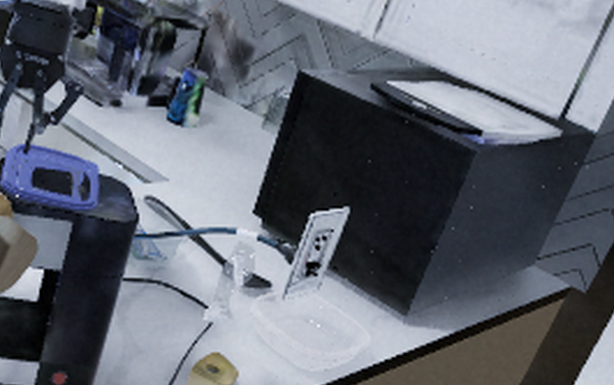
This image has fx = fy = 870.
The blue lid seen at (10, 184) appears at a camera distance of 0.95 m.
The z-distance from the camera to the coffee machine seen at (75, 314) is 1.01 m.
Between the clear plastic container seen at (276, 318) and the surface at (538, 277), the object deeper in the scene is the surface at (538, 277).
